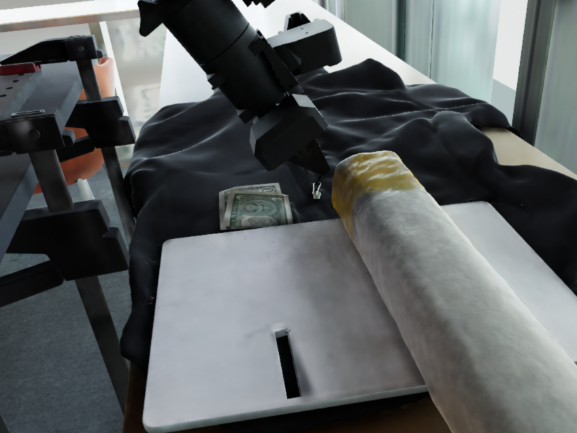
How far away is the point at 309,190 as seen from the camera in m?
0.558

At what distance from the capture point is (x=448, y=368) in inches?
10.77

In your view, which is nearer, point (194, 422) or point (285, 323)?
point (194, 422)

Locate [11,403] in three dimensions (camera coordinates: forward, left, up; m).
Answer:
(1.297, 0.652, -0.440)

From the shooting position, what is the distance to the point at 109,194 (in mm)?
2225

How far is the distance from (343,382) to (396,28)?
1.577 meters

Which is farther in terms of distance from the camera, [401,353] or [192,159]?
[192,159]

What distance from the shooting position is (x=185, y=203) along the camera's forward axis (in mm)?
531

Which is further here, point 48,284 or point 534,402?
point 48,284

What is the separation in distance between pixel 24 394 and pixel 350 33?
3.824 ft

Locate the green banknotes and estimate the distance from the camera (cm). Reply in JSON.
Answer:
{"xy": [245, 201], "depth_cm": 52.0}

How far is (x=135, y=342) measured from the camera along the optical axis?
0.379 metres

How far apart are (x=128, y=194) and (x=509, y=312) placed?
468 mm

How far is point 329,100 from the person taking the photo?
0.748 m

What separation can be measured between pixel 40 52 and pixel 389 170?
1.274 ft

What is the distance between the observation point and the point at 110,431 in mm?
1199

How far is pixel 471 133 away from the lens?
0.566 m

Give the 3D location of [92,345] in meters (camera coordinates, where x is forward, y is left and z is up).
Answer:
(1.446, 0.517, -0.341)

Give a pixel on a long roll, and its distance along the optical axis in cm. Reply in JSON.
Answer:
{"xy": [487, 336], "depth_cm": 27.1}
